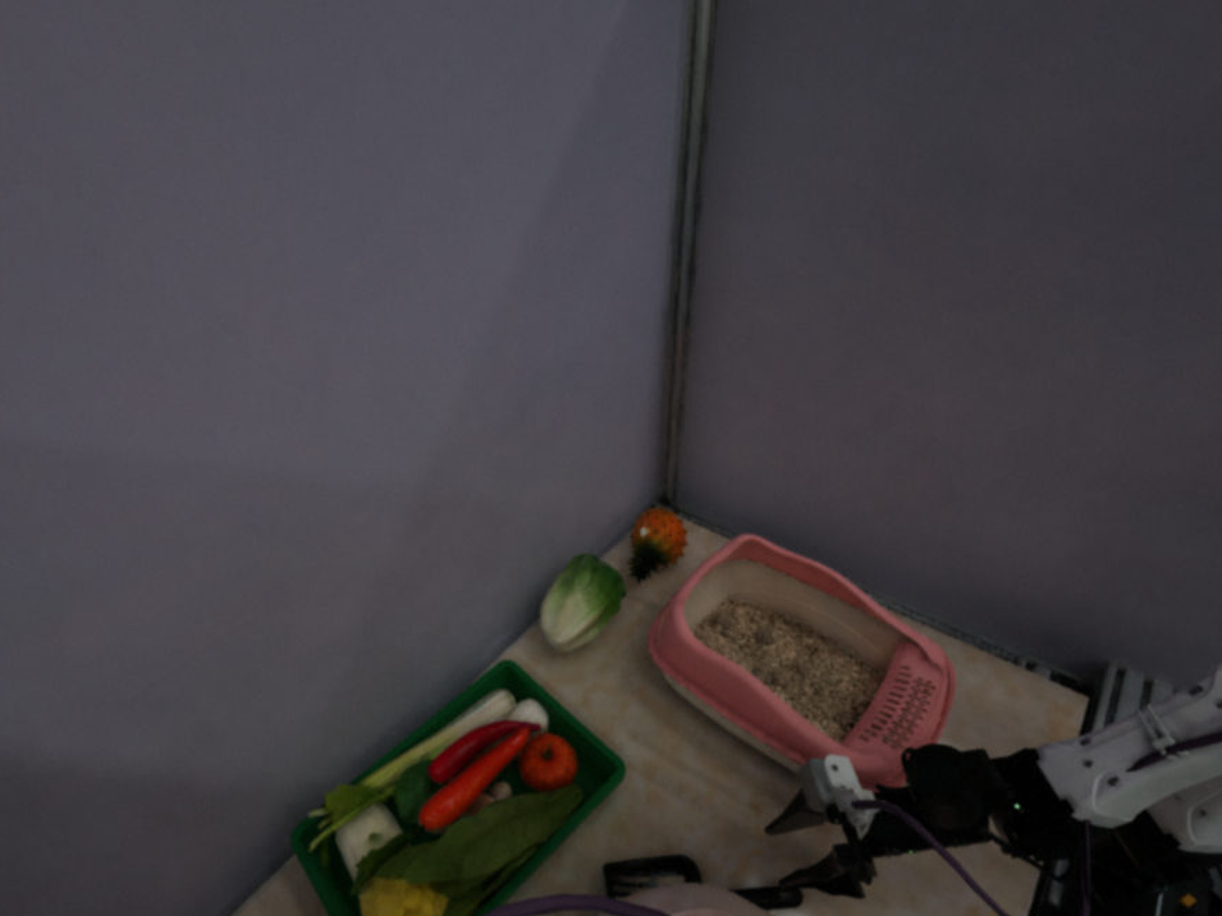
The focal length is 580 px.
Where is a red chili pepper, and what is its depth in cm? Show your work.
Pixel: (476, 742)
Edge pixels: (427, 773), (520, 722)
Span in the image = √((520 − 427)² + (773 − 722)²) = 106 px
True span ≈ 14.0 cm
Distance = focal length × true span ÷ span in the image = 580 × 14.0 ÷ 106 = 76.6 cm
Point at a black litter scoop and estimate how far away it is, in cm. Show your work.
Pixel: (631, 869)
Edge pixels: (605, 881), (696, 866)
Span in the image = √((696 − 605)² + (881 − 866)²) = 92 px
True span ≈ 11.1 cm
Distance = focal length × true span ÷ span in the image = 580 × 11.1 ÷ 92 = 70.0 cm
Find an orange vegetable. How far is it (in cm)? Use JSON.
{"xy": [432, 820], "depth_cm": 68.4}
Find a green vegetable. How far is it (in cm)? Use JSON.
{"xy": [526, 823], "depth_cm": 68.4}
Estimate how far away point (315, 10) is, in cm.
42.6
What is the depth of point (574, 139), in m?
0.659
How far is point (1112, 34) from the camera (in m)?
0.527
